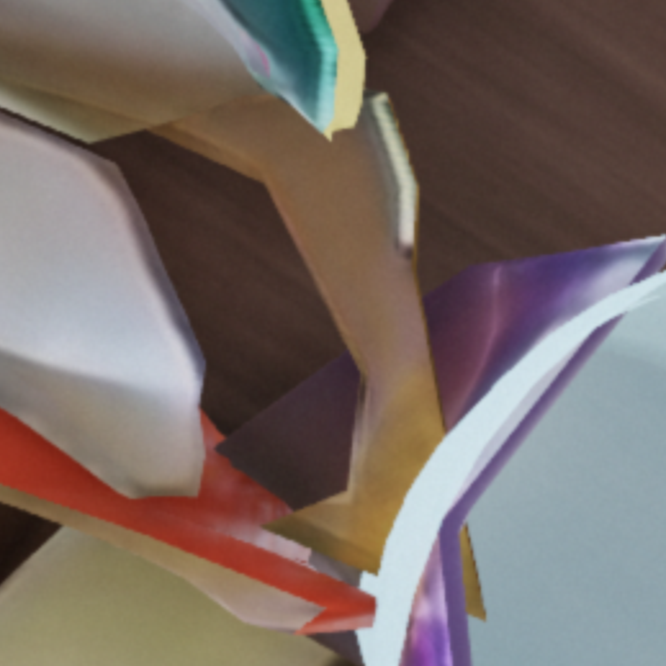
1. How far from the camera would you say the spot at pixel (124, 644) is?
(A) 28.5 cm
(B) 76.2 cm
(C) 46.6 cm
(A) 28.5 cm
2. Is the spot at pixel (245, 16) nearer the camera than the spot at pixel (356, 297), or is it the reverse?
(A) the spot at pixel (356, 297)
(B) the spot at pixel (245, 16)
(B) the spot at pixel (245, 16)
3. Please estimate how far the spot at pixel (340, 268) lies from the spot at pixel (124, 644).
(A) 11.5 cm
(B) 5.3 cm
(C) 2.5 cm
(A) 11.5 cm
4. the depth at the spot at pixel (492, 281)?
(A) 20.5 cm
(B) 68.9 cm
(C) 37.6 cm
(A) 20.5 cm
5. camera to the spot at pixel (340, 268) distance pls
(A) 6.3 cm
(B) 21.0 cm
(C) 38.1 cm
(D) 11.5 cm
(B) 21.0 cm
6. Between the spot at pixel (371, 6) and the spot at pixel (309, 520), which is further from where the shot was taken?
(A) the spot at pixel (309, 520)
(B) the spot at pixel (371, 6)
(B) the spot at pixel (371, 6)
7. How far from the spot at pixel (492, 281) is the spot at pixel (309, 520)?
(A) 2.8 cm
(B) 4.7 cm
(B) 4.7 cm
